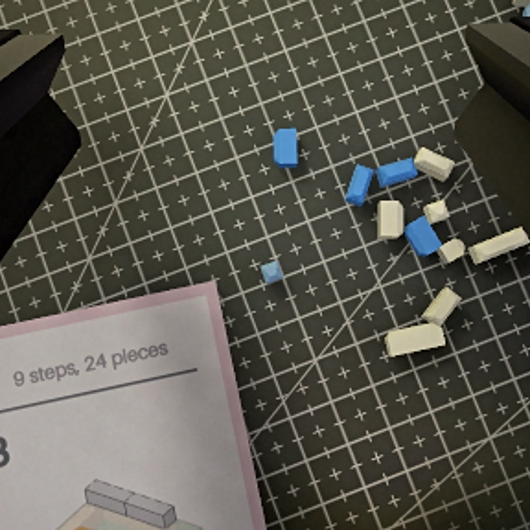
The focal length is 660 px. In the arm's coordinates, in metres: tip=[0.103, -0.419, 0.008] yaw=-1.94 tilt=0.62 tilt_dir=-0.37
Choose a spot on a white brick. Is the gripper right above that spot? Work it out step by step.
White brick: pixel (433, 164)
Going straight down, the gripper lands at: (267, 123)
Offset right in the image ~ 0.037 m
Offset up in the image ~ -0.012 m
Image right, in the arm's axes = (cos(yaw), sin(yaw)) = (cos(-1.94), sin(-1.94)) = (-0.361, -0.933)
Image up, in the arm's axes = (-sin(yaw), cos(yaw)) = (0.933, -0.361)
Move = offset right * image right + offset up * image up = 0.037 * (-0.361, -0.933) + (-0.012) * (0.933, -0.361) = (-0.025, -0.030) m
New position = tip + move = (0.103, -0.419) + (-0.025, -0.030) = (0.078, -0.449) m
Distance to move = sqrt((-0.025)**2 + (-0.030)**2) = 0.039 m
Lined up (within 0.02 m)? 0.039 >= 0.02, so no
